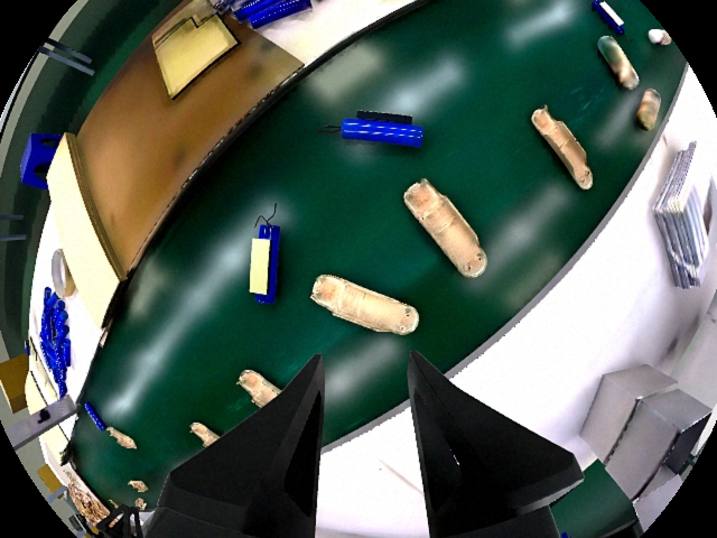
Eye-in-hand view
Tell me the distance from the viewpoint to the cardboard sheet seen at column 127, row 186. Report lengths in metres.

0.225m

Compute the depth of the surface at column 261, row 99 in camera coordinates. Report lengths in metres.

0.202m

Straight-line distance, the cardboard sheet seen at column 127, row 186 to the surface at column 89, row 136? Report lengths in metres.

0.183m

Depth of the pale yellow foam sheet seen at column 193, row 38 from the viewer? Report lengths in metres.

0.194m

